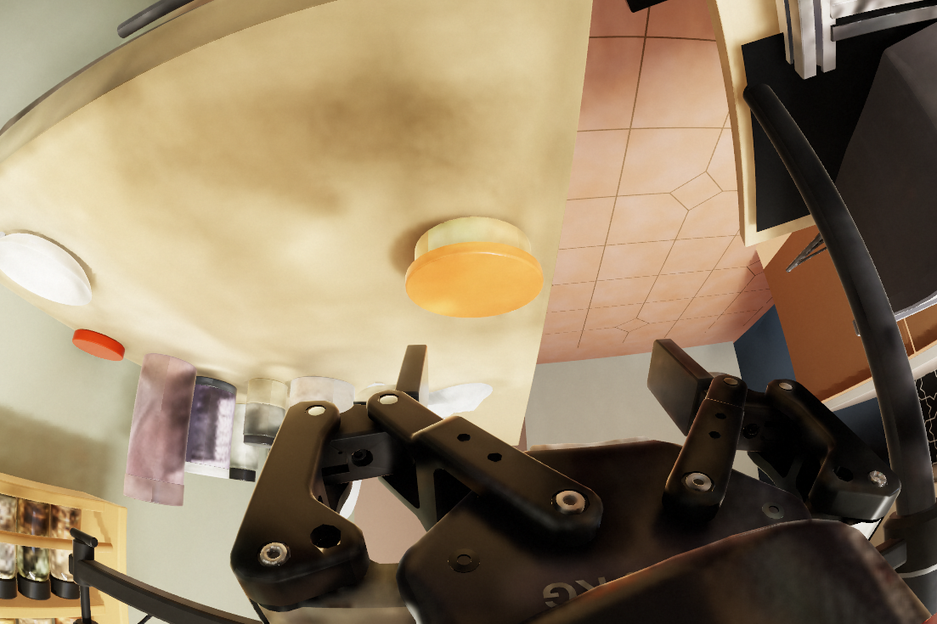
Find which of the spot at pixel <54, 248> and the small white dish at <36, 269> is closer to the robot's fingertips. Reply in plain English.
When the spot at pixel <54, 248> and the small white dish at <36, 269> are compared by distance to the fingertips, the closer is the spot at pixel <54, 248>.
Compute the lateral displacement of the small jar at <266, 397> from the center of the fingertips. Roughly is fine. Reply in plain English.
The side offset from the fingertips to the small jar at <266, 397> works out to 28 cm to the left.
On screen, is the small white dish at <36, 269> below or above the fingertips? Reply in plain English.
In the image, the small white dish at <36, 269> is above the fingertips.
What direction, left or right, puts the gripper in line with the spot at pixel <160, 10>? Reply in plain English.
The spot at pixel <160, 10> is positioned to the gripper's left.
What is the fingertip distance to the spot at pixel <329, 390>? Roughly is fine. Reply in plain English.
The spot at pixel <329, 390> lies roughly 38 cm from the fingertips.
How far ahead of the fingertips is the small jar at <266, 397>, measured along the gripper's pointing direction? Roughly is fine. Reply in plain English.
The forward distance from the fingertips along the gripper's pointing direction to the small jar at <266, 397> is 28 cm.
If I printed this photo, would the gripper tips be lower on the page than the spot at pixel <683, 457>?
No.
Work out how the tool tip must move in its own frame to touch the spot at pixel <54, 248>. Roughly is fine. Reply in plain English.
In the gripper's own frame, the offset from the fingertips to the spot at pixel <54, 248> is 32 cm to the left, 4 cm up and 6 cm forward.
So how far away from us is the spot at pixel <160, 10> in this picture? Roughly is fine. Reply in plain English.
The spot at pixel <160, 10> has a depth from the camera of 15 cm.
